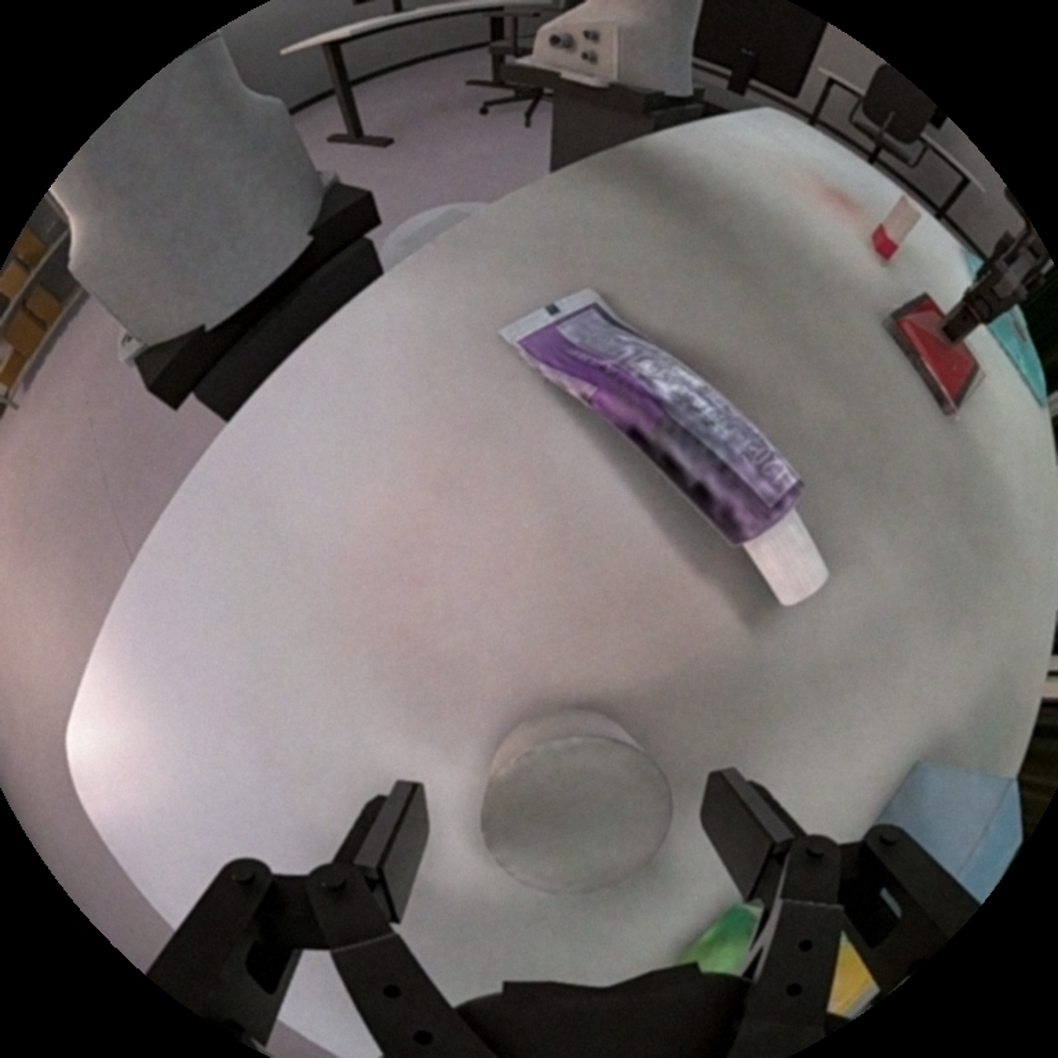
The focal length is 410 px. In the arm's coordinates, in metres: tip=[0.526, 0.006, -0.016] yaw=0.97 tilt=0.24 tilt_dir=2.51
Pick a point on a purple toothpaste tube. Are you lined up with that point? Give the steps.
Purple toothpaste tube: pixel (715, 473)
Where the gripper would land: (560, 769)
Offset right in the picture ≈ 0.049 m
Offset up in the picture ≈ 0.099 m
Picture right, in the arm's axes = (cos(yaw), sin(yaw)) = (cos(0.97), sin(0.97)) = (0.565, 0.825)
Picture up, in the arm's axes = (-sin(yaw), cos(yaw)) = (-0.825, 0.565)
Move = offset right × picture right + offset up × picture up = 0.049 × (0.565, 0.825) + 0.099 × (-0.825, 0.565) = (-0.054, 0.096) m
Target = tip + move = (0.526, 0.006) + (-0.054, 0.096) = (0.472, 0.102) m
Distance to move = √((-0.054)² + 0.096²) = 0.110 m
Lined up (within 0.02 m)? 0.110 ≥ 0.02, so no
